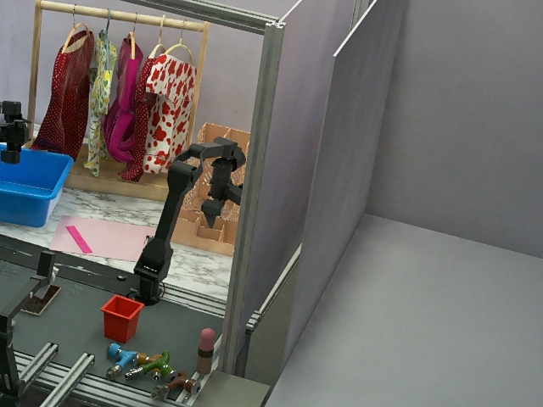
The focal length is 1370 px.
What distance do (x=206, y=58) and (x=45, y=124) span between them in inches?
23.18

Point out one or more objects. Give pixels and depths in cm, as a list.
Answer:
- brown tap (179, 381): 357.8 cm
- dark red dotted garment (55, 135): 434.2 cm
- small red bin (120, 308): 377.5 cm
- pink clipboard (134, 240): 422.7 cm
- pink-topped cylinder (204, 365): 363.3 cm
- light blue tap (115, 353): 364.2 cm

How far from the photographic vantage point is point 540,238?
4.49 metres

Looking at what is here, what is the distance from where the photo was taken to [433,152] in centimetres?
446.5

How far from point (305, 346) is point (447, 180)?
0.93m

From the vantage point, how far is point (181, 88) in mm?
4411

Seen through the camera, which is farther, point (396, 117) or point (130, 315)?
point (396, 117)

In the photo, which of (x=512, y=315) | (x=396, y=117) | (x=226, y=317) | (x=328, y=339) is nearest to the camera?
(x=226, y=317)

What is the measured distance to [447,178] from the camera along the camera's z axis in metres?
4.49

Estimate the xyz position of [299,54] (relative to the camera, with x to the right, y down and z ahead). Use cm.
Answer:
(7.4, -40.1, 367.6)

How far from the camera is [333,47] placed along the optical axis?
412.0 cm

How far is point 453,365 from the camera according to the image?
3.89m

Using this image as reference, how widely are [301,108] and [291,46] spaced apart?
366 mm

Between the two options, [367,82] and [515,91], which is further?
[515,91]

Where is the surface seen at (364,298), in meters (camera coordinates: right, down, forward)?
(0.282, 0.287, 4.144)

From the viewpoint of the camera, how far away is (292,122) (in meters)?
3.81

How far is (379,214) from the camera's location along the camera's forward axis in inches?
181.77

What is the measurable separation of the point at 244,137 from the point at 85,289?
783mm
